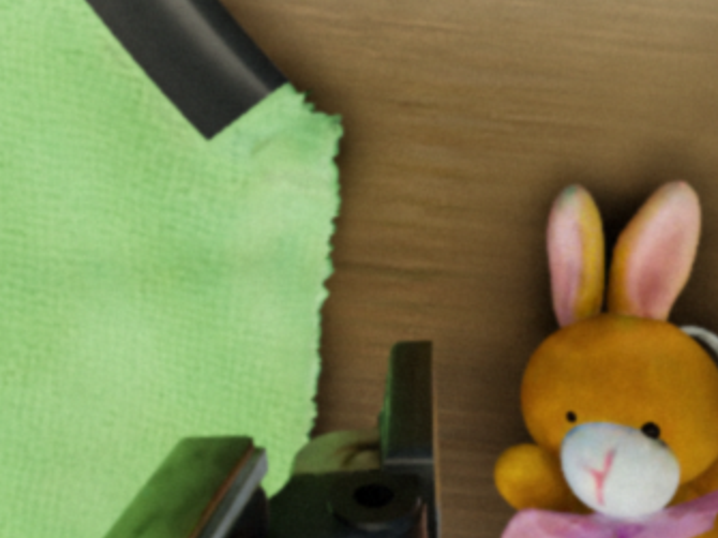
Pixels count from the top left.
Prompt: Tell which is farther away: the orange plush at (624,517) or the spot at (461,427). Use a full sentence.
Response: Between the orange plush at (624,517) and the spot at (461,427), the object deeper in the scene is the spot at (461,427).

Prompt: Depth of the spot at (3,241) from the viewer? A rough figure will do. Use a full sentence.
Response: Seen from the camera, the spot at (3,241) lies at a depth of 19 cm.

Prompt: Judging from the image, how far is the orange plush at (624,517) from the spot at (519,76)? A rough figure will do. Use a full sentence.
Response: The distance of the orange plush at (624,517) from the spot at (519,76) is about 8 cm.

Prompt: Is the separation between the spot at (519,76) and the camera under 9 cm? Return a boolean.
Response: False

